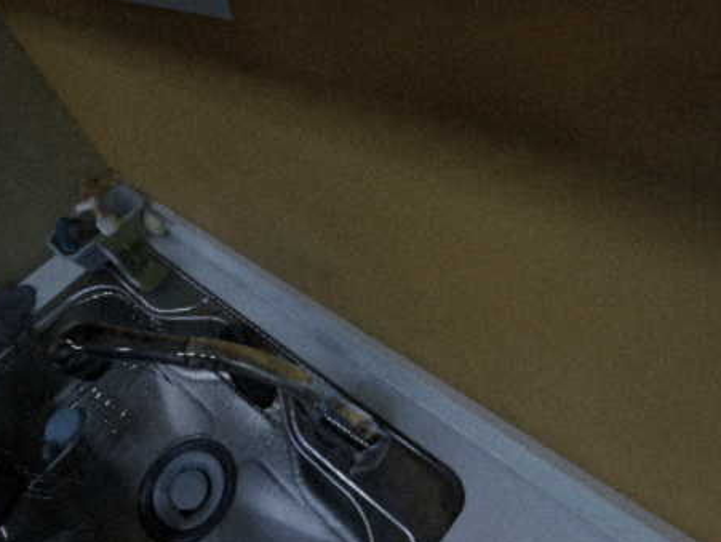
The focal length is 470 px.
- Work out how far the grey drain cover at column 199, row 491 is from the camera's viewpoint. Use cm. No need to be exact. Format: JSON
- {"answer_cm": 80}
- Which would the camera see as farther away: point column 664, row 277 or point column 262, row 530? Format: JSON
- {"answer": "point column 262, row 530"}
- How far does the camera sit from the soap dispenser bottle at column 112, row 229, in cm? No need to be exact. Format: JSON
- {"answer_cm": 75}
- which one is more distant point column 545, row 328 or point column 408, row 360
Format: JSON
- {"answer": "point column 408, row 360"}
